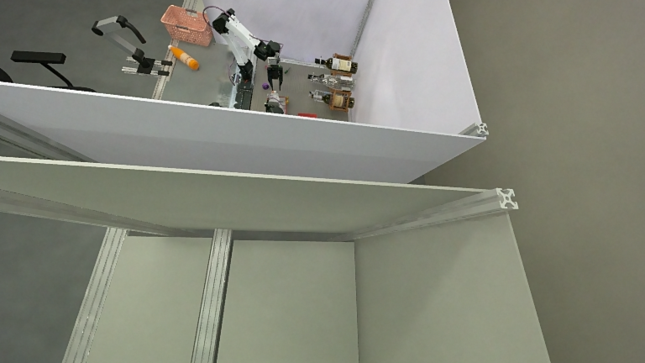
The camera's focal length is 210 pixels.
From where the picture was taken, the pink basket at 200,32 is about 1.4 metres away.
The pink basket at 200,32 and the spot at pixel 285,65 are 0.6 metres apart.
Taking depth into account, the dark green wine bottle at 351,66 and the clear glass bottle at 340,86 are 0.2 metres apart.
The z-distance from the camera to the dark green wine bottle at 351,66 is 1.4 metres.
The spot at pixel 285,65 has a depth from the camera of 1.6 metres.
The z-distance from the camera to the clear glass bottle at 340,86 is 1.3 metres.
